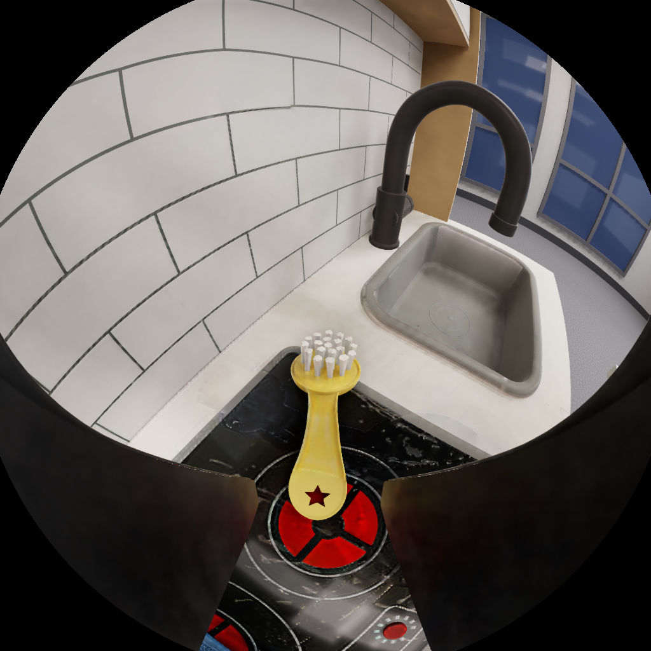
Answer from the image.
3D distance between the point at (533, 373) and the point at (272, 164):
0.248 metres.
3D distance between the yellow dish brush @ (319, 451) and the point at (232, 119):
0.177 metres.
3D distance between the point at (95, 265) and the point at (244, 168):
0.092 metres.
